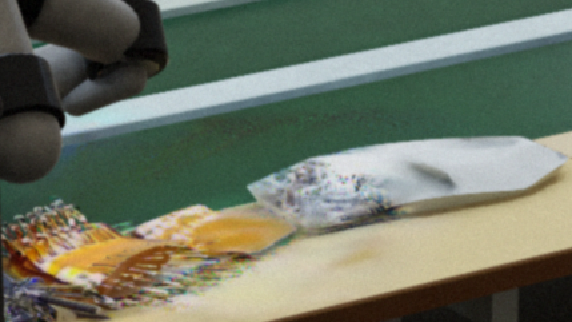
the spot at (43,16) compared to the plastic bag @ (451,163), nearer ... spot at (43,16)
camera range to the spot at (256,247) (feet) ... 14
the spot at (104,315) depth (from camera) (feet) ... 13
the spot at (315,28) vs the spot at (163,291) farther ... spot at (315,28)
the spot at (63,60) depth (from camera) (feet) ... 12
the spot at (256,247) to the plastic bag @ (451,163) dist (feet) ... 1
